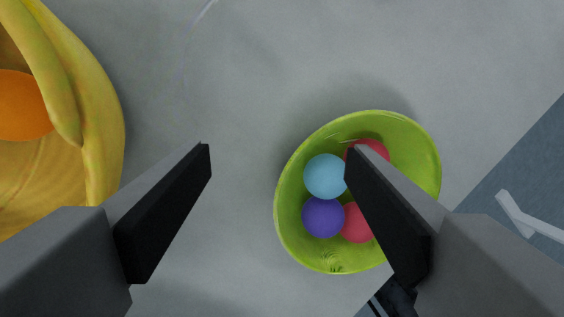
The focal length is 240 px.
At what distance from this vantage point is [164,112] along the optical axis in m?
0.181

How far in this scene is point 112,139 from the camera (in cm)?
10.5

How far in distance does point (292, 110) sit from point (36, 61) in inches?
6.33

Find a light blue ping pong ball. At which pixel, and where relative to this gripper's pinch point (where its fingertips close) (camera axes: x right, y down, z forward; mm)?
(315, 177), offset (28, 15, 107)

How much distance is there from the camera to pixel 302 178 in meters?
0.223

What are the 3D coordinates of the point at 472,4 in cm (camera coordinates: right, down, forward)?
(17.5, -14.2, 21.7)

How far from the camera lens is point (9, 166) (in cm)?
16.0

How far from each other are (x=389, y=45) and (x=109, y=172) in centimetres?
22.7

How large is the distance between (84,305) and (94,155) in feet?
0.223

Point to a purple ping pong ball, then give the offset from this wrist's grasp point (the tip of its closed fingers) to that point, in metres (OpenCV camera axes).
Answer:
(325, 219), offset (0.038, 0.050, 0.116)

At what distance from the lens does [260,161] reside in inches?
8.39

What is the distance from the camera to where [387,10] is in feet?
0.653

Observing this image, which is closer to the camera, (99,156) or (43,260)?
(43,260)

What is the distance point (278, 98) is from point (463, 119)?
0.686ft

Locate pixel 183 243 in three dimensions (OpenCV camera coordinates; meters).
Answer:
(-0.092, 0.080, 0.220)

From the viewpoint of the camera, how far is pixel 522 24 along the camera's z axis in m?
0.238

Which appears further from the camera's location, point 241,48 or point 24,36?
point 241,48

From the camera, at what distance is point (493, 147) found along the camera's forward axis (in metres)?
0.284

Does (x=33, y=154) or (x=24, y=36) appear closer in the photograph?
(x=24, y=36)
